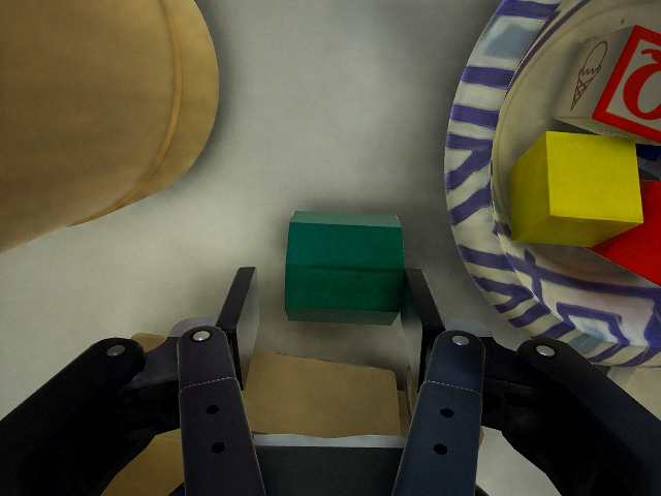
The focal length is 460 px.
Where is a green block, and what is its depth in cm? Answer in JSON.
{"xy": [319, 259], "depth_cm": 15.1}
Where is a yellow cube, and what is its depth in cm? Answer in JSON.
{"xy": [554, 191], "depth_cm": 14.3}
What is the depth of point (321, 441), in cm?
8.7
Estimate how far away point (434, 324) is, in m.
0.120
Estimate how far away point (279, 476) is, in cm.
7.8
